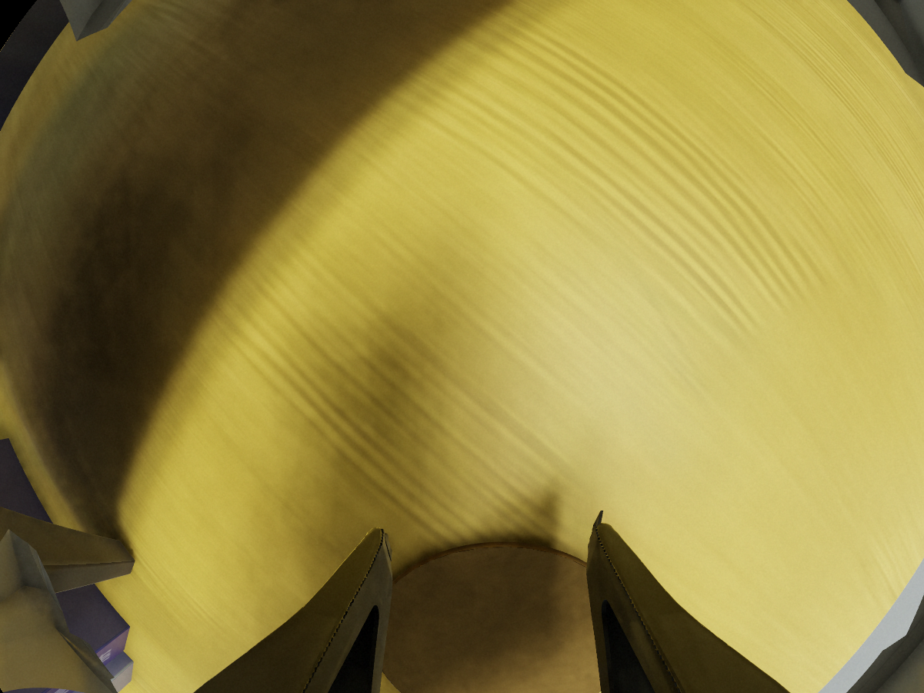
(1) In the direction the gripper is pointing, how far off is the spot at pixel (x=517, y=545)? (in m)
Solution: Still 0.016 m.
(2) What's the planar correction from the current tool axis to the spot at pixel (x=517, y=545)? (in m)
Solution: You'd move 0.009 m to the right and 0.023 m down.
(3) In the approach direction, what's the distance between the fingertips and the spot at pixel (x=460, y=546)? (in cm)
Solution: 1.8 cm along the approach axis.
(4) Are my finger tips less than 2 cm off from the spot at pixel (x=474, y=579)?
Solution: no
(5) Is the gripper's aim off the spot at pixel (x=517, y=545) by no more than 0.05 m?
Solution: yes
